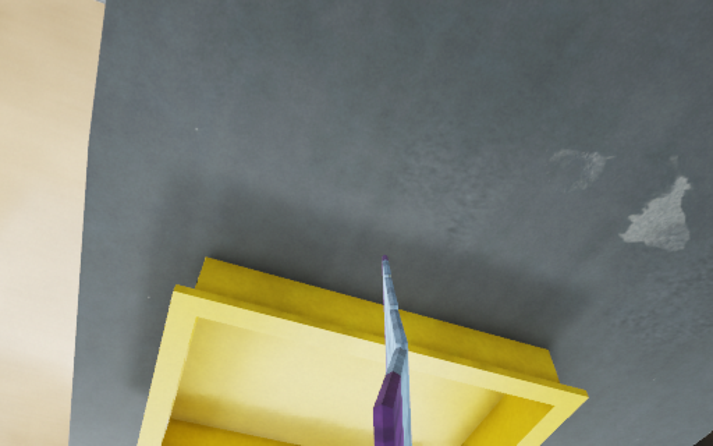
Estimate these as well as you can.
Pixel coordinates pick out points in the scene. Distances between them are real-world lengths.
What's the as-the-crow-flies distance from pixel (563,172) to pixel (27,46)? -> About 1.157 m.
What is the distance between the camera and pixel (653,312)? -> About 0.526 m.
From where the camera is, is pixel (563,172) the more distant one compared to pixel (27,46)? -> No.
